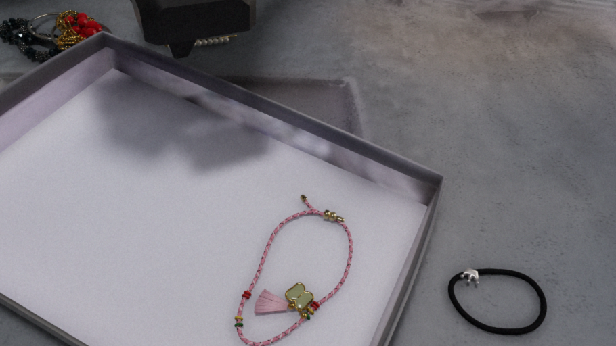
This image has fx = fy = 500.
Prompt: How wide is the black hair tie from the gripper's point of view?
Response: 4.5 cm.

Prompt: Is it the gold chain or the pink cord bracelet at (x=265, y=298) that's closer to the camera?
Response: The pink cord bracelet.

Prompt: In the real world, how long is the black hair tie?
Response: 6.3 cm.

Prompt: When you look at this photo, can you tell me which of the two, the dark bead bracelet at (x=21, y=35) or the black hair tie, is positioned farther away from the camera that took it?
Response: The dark bead bracelet.

